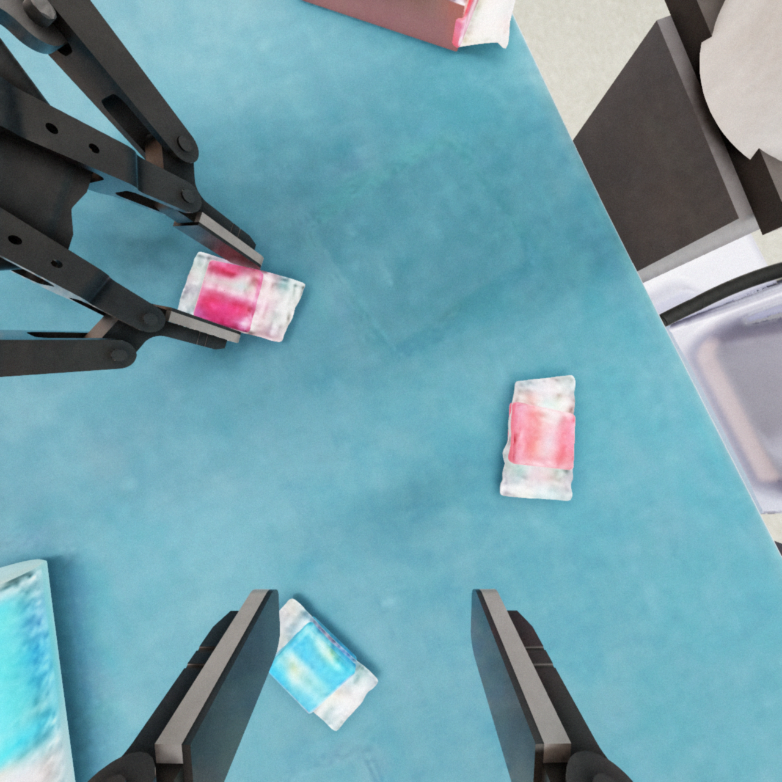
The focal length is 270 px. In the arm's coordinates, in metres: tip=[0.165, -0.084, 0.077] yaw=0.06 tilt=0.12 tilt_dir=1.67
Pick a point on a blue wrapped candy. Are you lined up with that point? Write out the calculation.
Blue wrapped candy: at (335, 683)
Spot straight below the gripper: (383, 513)
Offset right in the picture ≈ -0.026 m
Offset up in the picture ≈ -0.089 m
Picture right, in the arm's axes = (cos(yaw), sin(yaw)) = (cos(0.06), sin(0.06)) = (0.998, 0.060)
Picture up, in the arm's axes = (-sin(yaw), cos(yaw)) = (-0.060, 0.998)
Move = offset right × picture right + offset up × picture up = -0.026 × (0.998, 0.060) + (-0.089) × (-0.060, 0.998) = (-0.021, -0.090) m
Goal = tip + move = (0.165, -0.084) + (-0.021, -0.090) = (0.144, -0.174) m
Length of the move = √((-0.021)² + (-0.090)²) = 0.092 m
Lined up (within 0.02 m)? 0.092 ≥ 0.02, so no
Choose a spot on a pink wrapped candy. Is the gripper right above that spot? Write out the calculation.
Pink wrapped candy: at (274, 306)
Spot straight below the gripper: (383, 513)
Offset right in the picture ≈ -0.067 m
Offset up in the picture ≈ 0.126 m
Picture right, in the arm's axes = (cos(yaw), sin(yaw)) = (cos(0.06), sin(0.06)) = (0.998, 0.060)
Picture up, in the arm's axes = (-sin(yaw), cos(yaw)) = (-0.060, 0.998)
Move = offset right × picture right + offset up × picture up = -0.067 × (0.998, 0.060) + 0.126 × (-0.060, 0.998) = (-0.074, 0.122) m
Goal = tip + move = (0.165, -0.084) + (-0.074, 0.122) = (0.091, 0.038) m
Length of the move = √((-0.074)² + 0.122²) = 0.143 m
Lined up (within 0.02 m)? 0.143 ≥ 0.02, so no
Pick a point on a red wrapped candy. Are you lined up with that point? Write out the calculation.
Red wrapped candy: at (548, 464)
Spot straight below the gripper: (383, 513)
Offset right in the picture ≈ 0.094 m
Offset up in the picture ≈ 0.033 m
Picture right, in the arm's axes = (cos(yaw), sin(yaw)) = (cos(0.06), sin(0.06)) = (0.998, 0.060)
Picture up, in the arm's axes = (-sin(yaw), cos(yaw)) = (-0.060, 0.998)
Move = offset right × picture right + offset up × picture up = 0.094 × (0.998, 0.060) + 0.033 × (-0.060, 0.998) = (0.092, 0.039) m
Goal = tip + move = (0.165, -0.084) + (0.092, 0.039) = (0.257, -0.045) m
Length of the move = √(0.092² + 0.039²) = 0.100 m
Lined up (within 0.02 m)? 0.100 ≥ 0.02, so no
